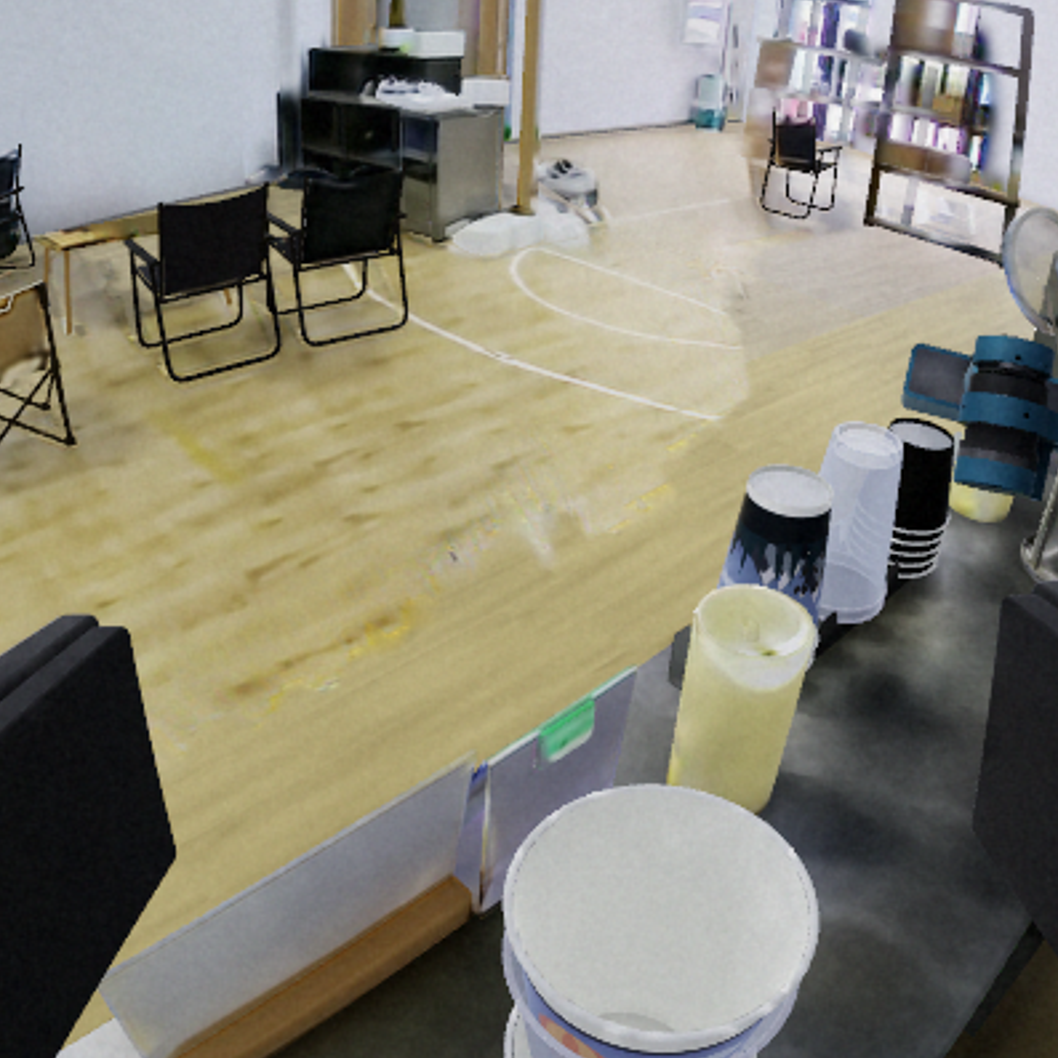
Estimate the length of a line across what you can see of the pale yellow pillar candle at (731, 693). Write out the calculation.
True size ≈ 6.9 cm
Edges: (685, 682), (794, 709)
Size in pixels = sqrt((794 - 685)^2 + (709 - 682)^2) = 112 px
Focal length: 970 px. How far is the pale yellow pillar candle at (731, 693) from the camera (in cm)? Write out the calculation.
Depth = focal length * true size / size in pixels = 970 * 6.9 / 112 = 59.8 cm
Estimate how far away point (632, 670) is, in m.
0.522
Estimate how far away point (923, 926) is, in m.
0.554
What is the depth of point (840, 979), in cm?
52.2
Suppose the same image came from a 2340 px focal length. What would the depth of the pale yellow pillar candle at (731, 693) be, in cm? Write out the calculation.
Depth = focal length * true size / size in pixels = 2340 * 6.9 / 112 = 144.2 cm
